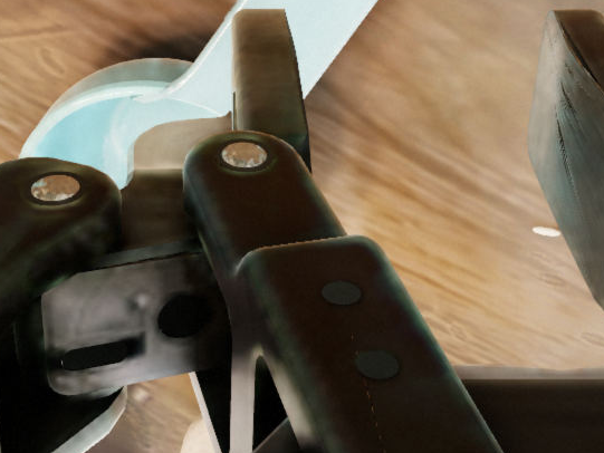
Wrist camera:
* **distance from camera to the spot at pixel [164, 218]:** 12.4 cm
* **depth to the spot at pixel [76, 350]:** 12.0 cm
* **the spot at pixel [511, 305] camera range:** 33.6 cm
